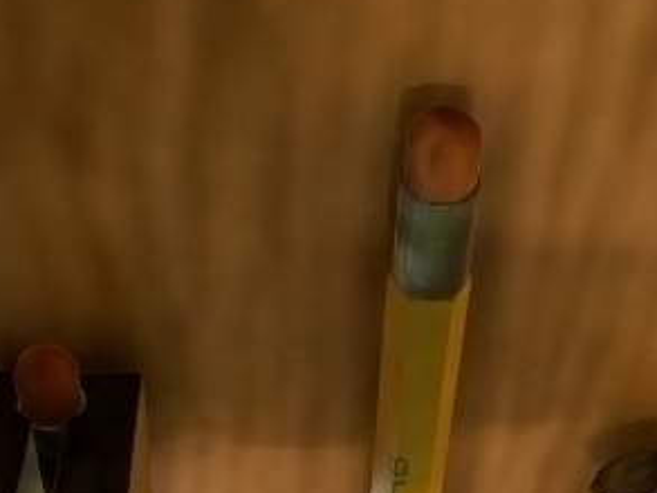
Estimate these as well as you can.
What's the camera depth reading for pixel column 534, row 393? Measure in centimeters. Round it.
Estimated at 17cm.
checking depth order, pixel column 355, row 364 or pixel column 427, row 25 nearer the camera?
Pixel column 427, row 25 is in front.
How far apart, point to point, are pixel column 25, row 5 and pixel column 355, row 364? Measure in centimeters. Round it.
6cm
